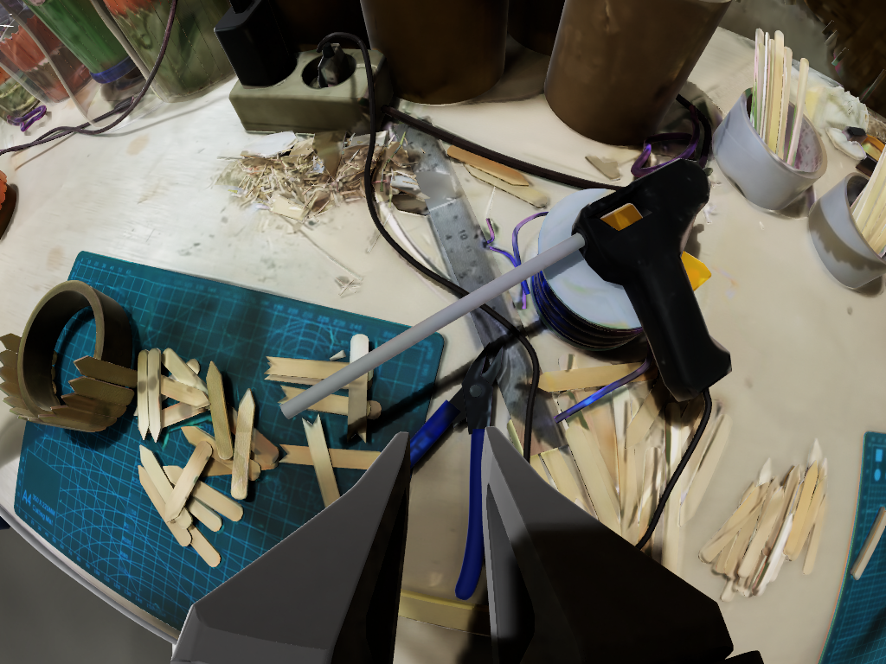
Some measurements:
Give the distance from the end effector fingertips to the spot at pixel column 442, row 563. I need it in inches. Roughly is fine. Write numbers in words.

five inches

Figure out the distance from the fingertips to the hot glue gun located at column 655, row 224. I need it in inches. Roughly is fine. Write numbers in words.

six inches

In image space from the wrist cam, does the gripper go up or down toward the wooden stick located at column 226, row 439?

down

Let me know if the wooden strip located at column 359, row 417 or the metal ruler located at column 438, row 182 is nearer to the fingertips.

the wooden strip

